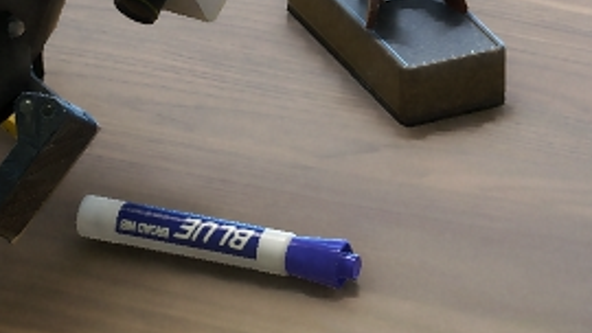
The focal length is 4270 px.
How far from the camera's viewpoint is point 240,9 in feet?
6.34

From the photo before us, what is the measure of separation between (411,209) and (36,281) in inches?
6.38

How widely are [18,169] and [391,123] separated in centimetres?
23.7

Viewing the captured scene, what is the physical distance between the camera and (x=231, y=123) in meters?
1.84

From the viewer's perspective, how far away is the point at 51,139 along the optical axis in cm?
165.2

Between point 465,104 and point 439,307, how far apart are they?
0.16m

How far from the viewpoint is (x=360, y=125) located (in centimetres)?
183.7

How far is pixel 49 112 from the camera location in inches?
65.07

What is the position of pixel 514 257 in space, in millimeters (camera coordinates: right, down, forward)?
(89, 37, 1739)

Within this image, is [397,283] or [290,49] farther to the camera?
[290,49]

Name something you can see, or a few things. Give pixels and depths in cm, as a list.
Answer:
- blue marker [220,246]: 172.7 cm

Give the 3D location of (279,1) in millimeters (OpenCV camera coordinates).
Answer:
(-7, -75, 1940)

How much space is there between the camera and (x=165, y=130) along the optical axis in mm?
1837

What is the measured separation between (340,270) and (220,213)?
0.265ft

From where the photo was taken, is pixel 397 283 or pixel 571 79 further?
pixel 571 79

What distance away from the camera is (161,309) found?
5.602ft

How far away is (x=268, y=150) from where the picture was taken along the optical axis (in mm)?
1820
